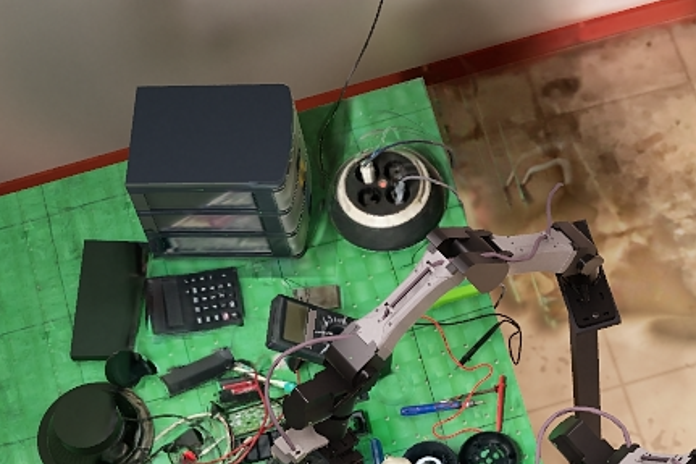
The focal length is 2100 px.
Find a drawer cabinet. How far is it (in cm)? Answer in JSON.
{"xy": [210, 144], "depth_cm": 353.1}
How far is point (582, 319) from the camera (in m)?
3.566
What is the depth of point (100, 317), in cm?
367.3
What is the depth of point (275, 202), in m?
3.545
